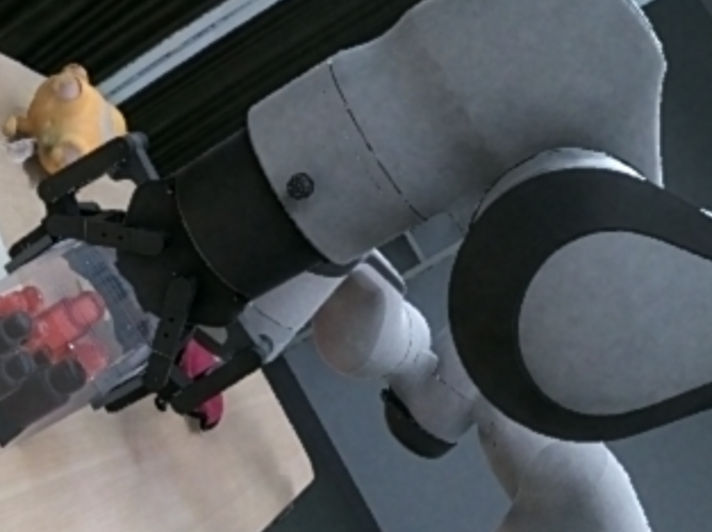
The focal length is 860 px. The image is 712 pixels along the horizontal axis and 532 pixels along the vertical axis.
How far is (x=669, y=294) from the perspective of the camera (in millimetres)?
273

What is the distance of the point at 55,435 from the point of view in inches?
25.75

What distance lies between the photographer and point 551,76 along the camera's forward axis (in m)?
0.34

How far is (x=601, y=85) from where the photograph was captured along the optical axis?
348 millimetres

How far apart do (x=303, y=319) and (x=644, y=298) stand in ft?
1.78

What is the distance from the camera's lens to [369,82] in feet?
1.19

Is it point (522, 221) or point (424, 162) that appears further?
point (424, 162)

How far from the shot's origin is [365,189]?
366 millimetres

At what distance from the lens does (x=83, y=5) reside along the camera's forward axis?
4.392 feet

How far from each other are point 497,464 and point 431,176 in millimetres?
701

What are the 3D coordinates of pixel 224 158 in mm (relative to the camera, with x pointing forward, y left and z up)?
(391, 60, 50)

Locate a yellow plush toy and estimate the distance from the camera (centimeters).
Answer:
(55, 110), 90.6 centimeters

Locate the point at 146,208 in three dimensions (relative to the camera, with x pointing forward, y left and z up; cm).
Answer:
(41.6, 10.3, 2.9)

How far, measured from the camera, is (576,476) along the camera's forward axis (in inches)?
30.54

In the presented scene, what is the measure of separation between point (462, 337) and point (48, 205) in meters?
0.24

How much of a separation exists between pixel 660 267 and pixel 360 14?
138.0cm
